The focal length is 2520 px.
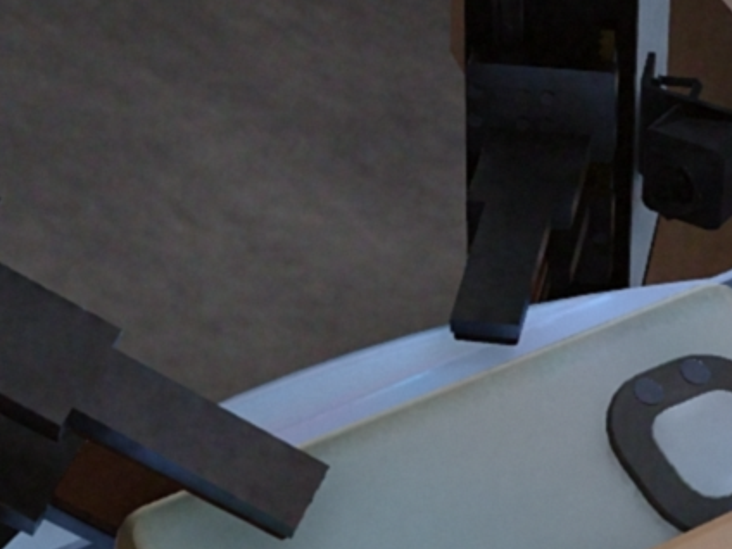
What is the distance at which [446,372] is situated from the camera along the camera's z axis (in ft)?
1.894

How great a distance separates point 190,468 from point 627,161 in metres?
0.226

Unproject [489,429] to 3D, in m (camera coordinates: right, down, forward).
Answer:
(0.025, 0.032, 0.519)

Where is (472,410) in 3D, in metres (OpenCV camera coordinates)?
(0.022, 0.028, 0.521)

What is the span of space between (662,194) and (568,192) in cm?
3.6

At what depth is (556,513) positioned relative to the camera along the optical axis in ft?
1.675

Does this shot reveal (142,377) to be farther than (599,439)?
No

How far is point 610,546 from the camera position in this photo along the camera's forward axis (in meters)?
0.509

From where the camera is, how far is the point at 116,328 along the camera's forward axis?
481mm

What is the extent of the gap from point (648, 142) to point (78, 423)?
224 millimetres

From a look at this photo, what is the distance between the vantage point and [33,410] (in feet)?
1.529

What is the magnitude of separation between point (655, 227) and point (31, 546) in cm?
27.8

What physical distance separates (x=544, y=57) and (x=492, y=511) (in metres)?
0.167

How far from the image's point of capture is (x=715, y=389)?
0.538 meters

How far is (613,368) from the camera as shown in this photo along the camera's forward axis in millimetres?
537

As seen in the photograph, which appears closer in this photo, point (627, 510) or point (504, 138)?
point (627, 510)

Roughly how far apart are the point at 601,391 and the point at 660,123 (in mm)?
134

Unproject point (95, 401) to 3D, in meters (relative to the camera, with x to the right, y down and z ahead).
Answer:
(-0.051, 0.024, 0.471)

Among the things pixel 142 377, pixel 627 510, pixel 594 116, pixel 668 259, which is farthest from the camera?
pixel 668 259

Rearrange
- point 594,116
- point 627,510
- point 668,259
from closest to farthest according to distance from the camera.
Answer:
point 627,510 → point 594,116 → point 668,259

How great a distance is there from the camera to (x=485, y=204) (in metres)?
0.619

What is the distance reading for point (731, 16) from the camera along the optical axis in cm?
104.5

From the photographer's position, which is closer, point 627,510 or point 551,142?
point 627,510
